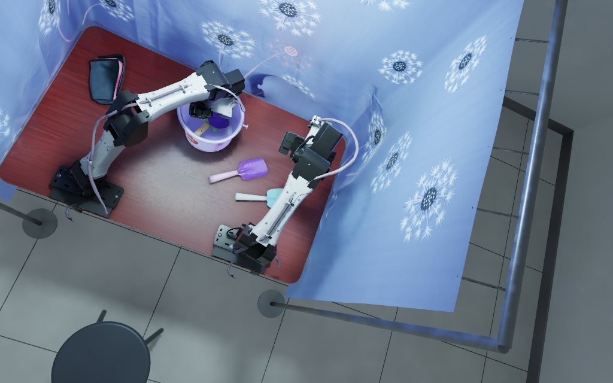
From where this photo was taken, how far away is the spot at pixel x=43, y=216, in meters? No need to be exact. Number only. 1.9
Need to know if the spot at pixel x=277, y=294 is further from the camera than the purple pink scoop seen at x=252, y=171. Yes
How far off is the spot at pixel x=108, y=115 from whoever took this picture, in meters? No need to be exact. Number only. 1.0
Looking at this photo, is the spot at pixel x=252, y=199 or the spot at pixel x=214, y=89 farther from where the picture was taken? spot at pixel x=252, y=199
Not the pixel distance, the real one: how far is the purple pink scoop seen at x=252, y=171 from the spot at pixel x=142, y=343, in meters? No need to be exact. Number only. 0.7
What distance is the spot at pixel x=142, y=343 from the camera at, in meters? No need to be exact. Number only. 1.5
